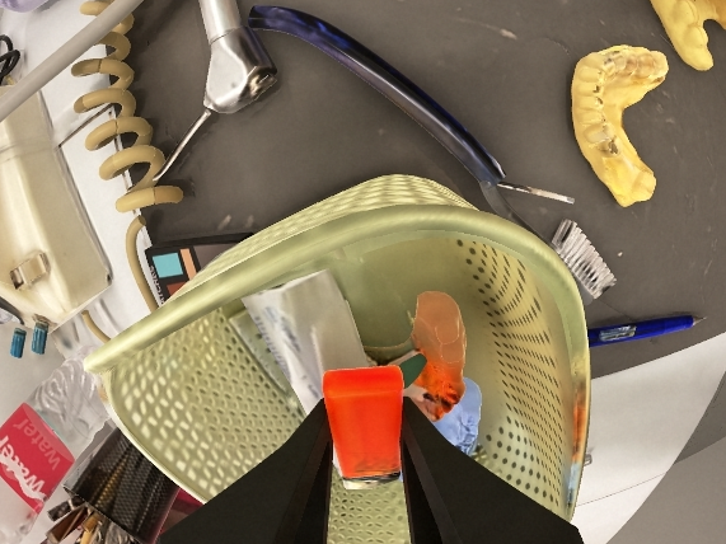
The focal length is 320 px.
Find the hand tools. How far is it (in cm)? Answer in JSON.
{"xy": [118, 542], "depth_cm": 12.3}
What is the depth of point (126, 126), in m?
0.101
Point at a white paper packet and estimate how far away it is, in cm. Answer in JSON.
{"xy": [304, 337], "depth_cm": 12.4}
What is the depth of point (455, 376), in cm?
13.7
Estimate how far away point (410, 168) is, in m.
0.122
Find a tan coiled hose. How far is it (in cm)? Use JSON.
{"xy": [113, 165], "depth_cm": 9.9}
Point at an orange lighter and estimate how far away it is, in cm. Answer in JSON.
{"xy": [376, 417], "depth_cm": 9.2}
